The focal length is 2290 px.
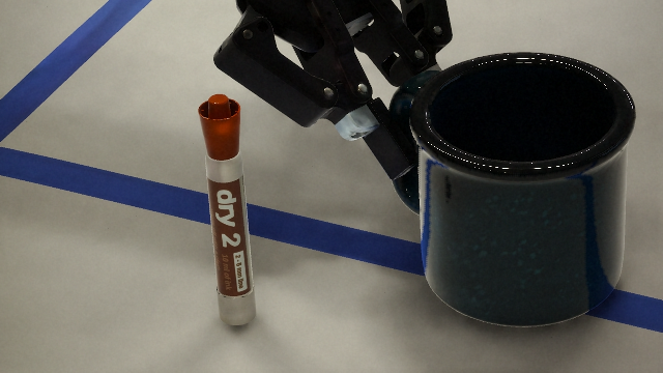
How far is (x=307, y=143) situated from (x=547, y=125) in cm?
15.7

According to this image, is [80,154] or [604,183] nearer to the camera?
[604,183]

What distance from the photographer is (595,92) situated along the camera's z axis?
107.0 centimetres

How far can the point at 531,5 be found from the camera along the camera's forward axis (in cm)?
131.3

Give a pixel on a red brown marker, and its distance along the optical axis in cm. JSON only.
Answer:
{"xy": [236, 280], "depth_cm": 106.2}

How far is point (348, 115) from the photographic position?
110.0 cm

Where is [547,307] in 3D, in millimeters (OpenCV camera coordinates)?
(100, 56, 1054)

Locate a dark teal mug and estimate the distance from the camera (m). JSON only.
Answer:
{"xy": [497, 256], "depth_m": 1.039}

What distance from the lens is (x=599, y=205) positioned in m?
1.036

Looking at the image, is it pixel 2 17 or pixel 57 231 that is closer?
pixel 57 231

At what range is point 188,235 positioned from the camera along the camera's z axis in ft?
3.740

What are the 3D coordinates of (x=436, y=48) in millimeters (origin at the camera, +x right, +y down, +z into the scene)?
(52, -69, 1135)

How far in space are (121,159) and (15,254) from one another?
0.310 ft

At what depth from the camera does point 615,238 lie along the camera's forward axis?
1.060 m

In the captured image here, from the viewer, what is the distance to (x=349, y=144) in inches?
47.31

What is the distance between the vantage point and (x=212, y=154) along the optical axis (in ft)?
3.363

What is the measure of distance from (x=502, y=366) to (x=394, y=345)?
0.053 m

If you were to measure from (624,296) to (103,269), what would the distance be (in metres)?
0.254

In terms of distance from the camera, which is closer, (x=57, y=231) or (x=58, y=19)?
(x=57, y=231)
